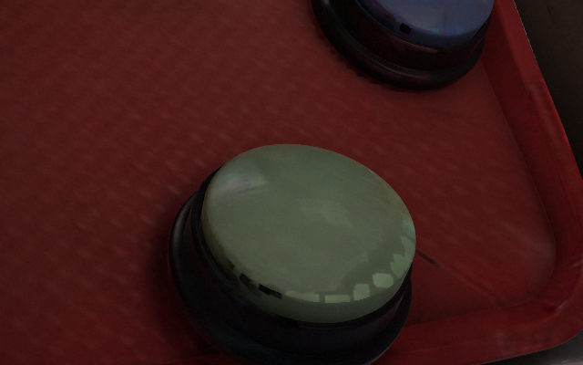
the green button at (x=250, y=278) z-depth: 24.4 cm.
the surface at (x=276, y=294) depth value: 24.2 cm.
the surface at (x=117, y=361) distance from the green button at (x=250, y=278): 5.9 cm.
the surface at (x=99, y=99) z-depth: 31.4 cm.
the surface at (x=99, y=99) → the surface at (x=195, y=119) length: 3.8 cm.
measured depth of the surface at (x=186, y=292): 26.3 cm.
lens-to-surface at (x=545, y=6) distance: 43.6 cm.
direct distance the surface at (x=545, y=6)–the surface at (x=186, y=292): 27.7 cm.
